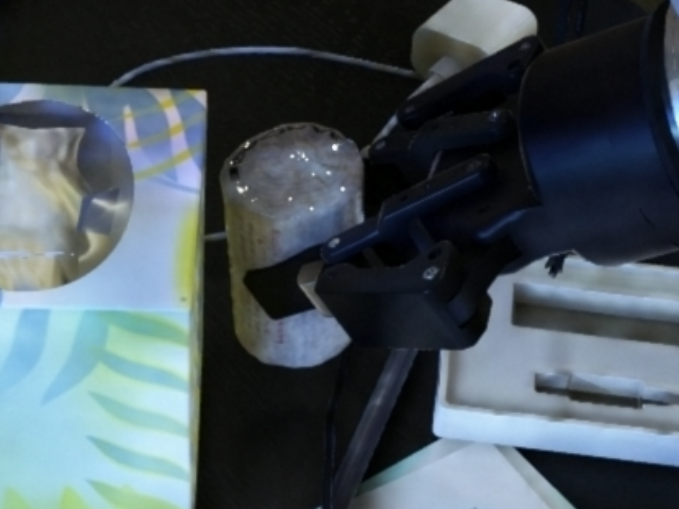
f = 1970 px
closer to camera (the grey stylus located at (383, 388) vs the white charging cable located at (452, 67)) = the grey stylus
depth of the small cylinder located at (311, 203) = 67.8 cm
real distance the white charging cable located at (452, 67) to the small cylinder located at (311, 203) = 22.6 cm
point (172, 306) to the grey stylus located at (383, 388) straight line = 16.0 cm
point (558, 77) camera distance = 61.9 cm
